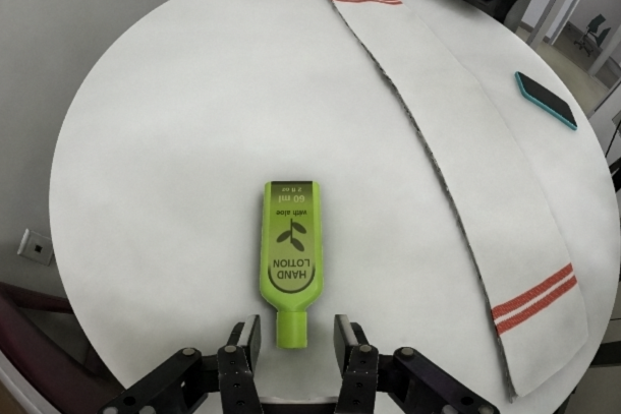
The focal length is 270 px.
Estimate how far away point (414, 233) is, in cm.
20.7
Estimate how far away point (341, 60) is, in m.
0.298
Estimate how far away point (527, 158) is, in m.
0.248
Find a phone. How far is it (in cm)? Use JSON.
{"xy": [561, 108], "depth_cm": 29.0}
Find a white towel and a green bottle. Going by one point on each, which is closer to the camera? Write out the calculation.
White towel: pixel (498, 242), depth ≈ 19.8 cm
Green bottle: pixel (284, 255), depth ≈ 17.7 cm
Compare the depths: 17.7 < 19.8
Closer to the camera: green bottle
